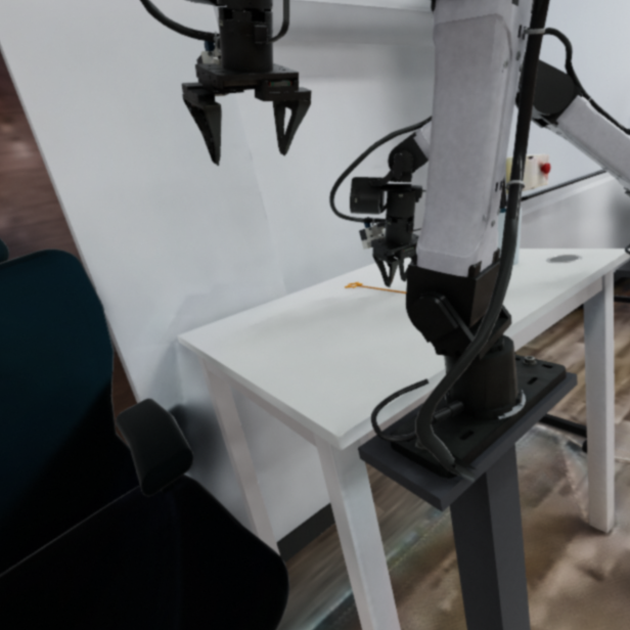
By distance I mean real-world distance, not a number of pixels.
distance from point (541, 171) to point (396, 169) is roughly 789 mm
distance from point (465, 426) to point (412, 420) is roughly 48 mm
distance from point (419, 141) to point (559, 374) is roughly 487 mm
The distance from the camera to point (465, 426) comes out to 349 mm.
Ranking point (419, 141) and point (412, 420) by depth, the farther comes out as point (419, 141).
The z-distance from the camera to point (474, 511) is 401 mm.
Out of point (541, 171) and point (396, 169), the one further from the camera is point (541, 171).
The camera is separated from point (559, 374) by 393 mm.
